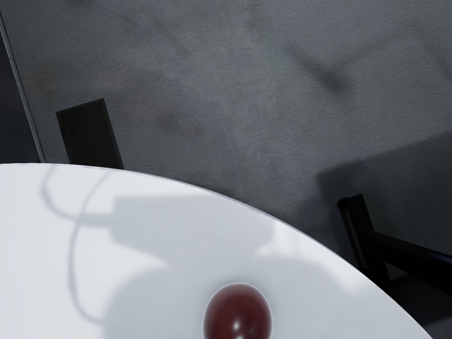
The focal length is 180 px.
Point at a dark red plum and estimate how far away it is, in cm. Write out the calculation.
Location: (230, 333)
Edge pixels: (202, 326), (272, 326)
Span in pixels = 272 - 202 = 70 px
True span ≈ 5.1 cm
Depth = focal length * true span / span in pixels = 180 * 5.1 / 70 = 13.1 cm
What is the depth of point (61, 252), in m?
0.17
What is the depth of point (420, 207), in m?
0.93
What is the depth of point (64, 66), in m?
0.93
